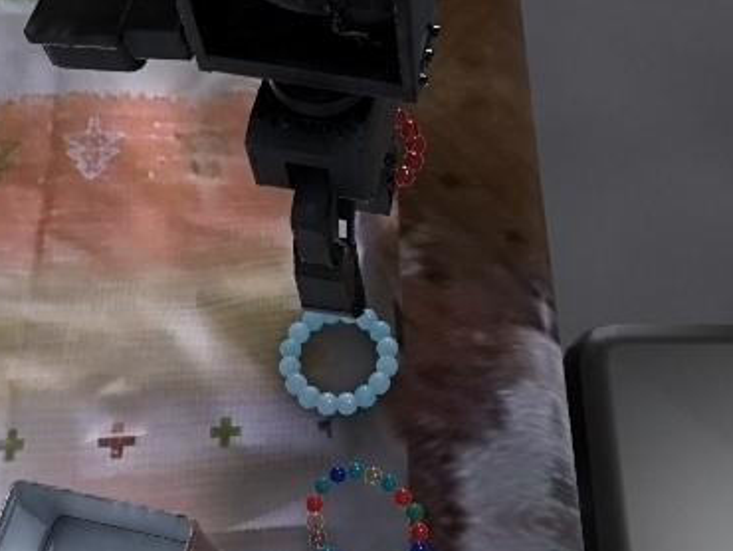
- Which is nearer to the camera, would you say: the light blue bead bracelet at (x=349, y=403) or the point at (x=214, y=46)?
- the point at (x=214, y=46)
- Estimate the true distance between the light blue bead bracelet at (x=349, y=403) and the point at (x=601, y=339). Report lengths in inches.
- 16.0 inches
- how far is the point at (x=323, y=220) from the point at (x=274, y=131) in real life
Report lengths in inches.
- 1.9 inches
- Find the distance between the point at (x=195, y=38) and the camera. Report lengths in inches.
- 19.4 inches
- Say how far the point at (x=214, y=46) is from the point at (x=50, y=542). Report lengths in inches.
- 12.5 inches
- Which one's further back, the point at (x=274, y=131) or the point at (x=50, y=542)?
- the point at (x=50, y=542)
